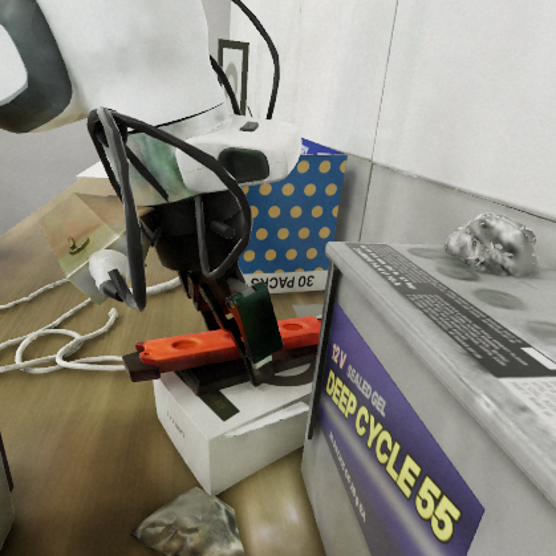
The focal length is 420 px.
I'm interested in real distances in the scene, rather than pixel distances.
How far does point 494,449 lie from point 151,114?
235mm

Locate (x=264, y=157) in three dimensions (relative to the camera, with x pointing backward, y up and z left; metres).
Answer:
(-0.256, 0.072, 0.008)

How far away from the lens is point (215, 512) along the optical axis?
0.976 feet

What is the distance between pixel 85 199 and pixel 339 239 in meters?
0.505

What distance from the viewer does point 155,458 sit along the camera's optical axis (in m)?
0.357

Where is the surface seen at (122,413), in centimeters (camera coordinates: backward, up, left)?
(-40.6, -13.4, 15.2)

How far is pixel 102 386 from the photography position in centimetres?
44.3

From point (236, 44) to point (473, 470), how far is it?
6.113 feet

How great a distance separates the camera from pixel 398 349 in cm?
18.9

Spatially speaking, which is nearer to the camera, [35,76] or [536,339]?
[536,339]

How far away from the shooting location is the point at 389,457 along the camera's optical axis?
0.195m

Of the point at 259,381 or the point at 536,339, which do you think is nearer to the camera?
the point at 536,339

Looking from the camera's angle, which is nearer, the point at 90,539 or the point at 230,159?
the point at 230,159

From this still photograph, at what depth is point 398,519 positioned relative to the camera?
7.28 inches

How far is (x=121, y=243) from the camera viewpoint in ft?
0.738

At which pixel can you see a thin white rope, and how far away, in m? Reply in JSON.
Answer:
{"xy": [29, 337], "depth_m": 0.499}

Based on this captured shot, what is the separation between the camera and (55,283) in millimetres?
666

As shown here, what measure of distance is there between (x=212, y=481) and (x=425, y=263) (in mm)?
226
